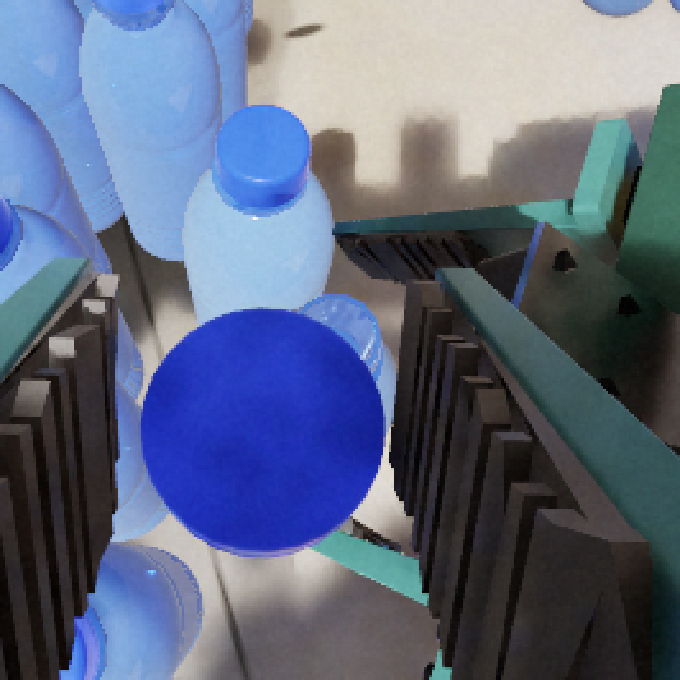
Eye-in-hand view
How much jaw opening does the blue bottle cap at pixel [282, 382] require?
(a) 28 mm
(b) 123 mm
(c) 13 mm
(d) 58 mm
(a) 28 mm
